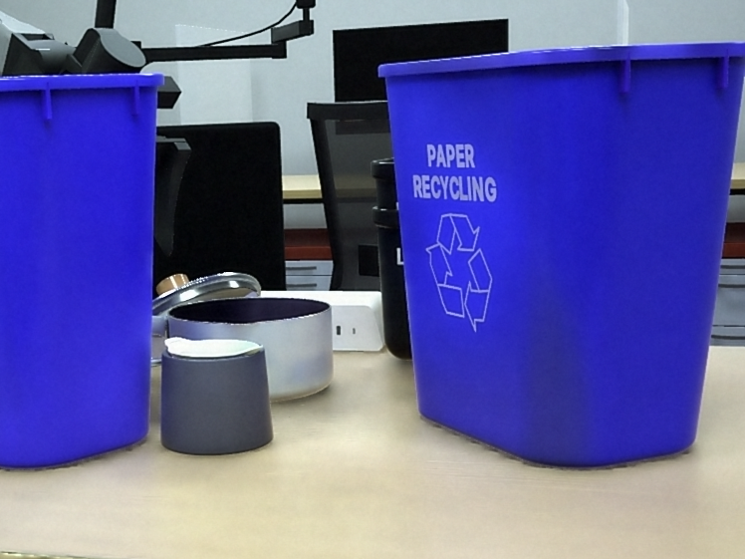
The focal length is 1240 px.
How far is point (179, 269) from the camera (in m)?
2.994
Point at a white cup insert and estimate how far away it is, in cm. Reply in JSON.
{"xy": [189, 350], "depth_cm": 107.0}
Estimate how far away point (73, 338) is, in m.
0.984
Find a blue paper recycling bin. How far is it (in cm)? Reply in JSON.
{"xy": [8, 340], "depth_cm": 96.5}
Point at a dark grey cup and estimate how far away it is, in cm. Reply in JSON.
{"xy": [225, 392], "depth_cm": 100.8}
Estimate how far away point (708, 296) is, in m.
0.928
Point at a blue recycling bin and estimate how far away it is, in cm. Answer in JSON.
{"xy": [604, 265], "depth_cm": 88.3}
